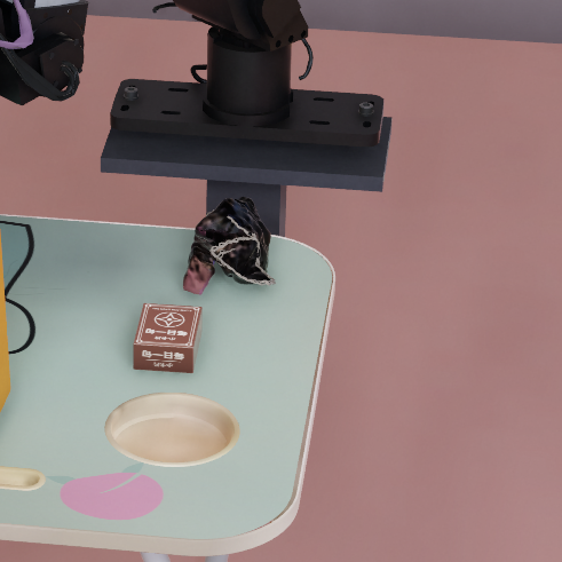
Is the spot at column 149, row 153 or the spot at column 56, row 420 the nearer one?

spot at column 56, row 420

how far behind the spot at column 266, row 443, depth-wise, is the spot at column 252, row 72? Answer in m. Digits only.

0.28

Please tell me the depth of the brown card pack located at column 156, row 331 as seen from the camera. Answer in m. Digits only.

1.86

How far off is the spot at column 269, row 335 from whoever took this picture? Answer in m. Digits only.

1.90

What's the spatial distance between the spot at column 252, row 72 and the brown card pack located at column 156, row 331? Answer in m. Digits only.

0.28

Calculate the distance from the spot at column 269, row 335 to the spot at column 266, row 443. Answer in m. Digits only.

0.13

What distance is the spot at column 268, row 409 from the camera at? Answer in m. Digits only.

1.82

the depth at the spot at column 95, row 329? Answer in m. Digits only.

1.90

